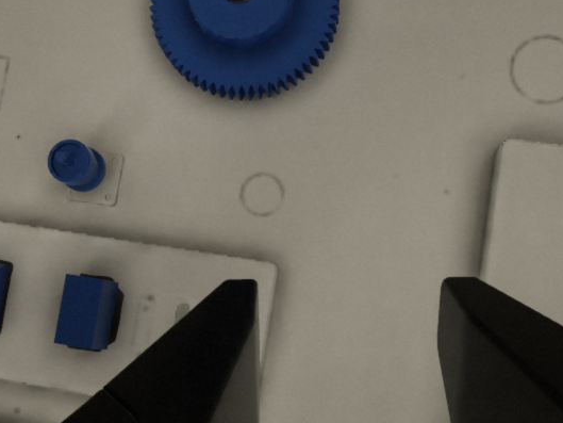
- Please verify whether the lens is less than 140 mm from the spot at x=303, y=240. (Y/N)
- N
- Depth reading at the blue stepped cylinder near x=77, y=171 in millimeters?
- I'd estimate 267 mm.
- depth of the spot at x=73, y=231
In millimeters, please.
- About 290 mm.
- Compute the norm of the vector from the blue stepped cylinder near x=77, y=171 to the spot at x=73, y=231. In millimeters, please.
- About 31 mm apart.
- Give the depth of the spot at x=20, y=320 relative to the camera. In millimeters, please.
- Roughly 279 mm from the viewpoint.
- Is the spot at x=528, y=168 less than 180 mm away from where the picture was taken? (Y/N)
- N
